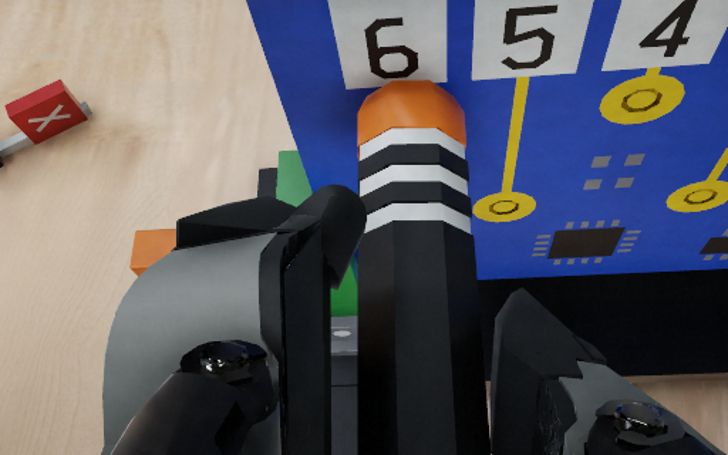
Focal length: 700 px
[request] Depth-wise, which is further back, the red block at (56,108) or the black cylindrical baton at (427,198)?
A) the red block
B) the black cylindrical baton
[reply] A)
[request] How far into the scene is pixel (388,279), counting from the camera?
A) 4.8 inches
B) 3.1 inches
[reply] A)
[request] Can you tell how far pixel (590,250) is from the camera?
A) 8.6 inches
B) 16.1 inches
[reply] A)
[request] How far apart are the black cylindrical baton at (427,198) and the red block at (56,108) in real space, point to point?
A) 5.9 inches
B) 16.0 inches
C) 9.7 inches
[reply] C)
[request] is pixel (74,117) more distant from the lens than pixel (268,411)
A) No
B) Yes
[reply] B)
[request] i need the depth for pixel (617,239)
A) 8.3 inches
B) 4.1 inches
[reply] A)
